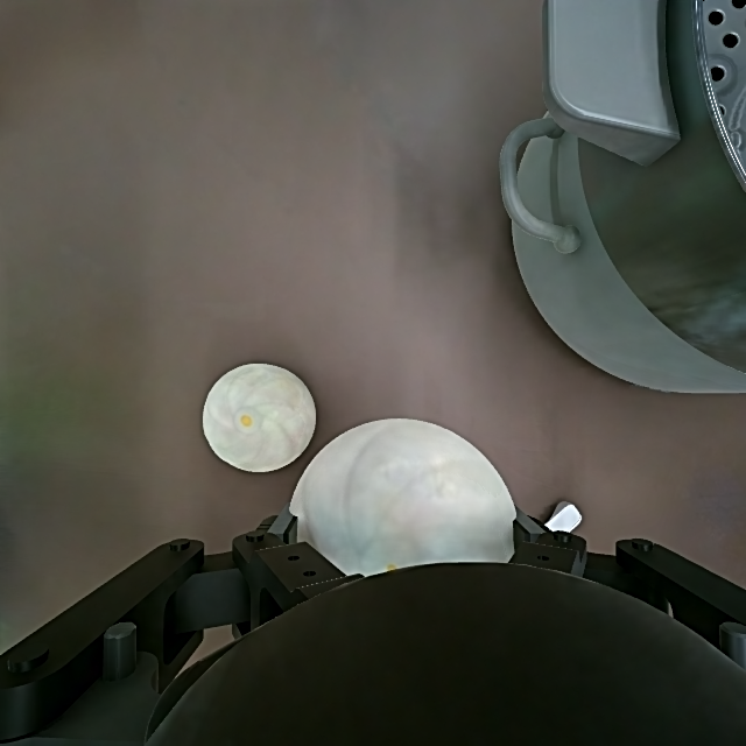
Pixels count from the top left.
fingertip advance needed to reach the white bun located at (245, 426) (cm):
13.7
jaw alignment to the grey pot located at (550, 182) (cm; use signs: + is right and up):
+8.9, +16.6
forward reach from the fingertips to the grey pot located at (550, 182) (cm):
8.0
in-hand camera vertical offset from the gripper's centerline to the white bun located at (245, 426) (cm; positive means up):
+2.5
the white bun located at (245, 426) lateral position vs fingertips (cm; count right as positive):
-9.6
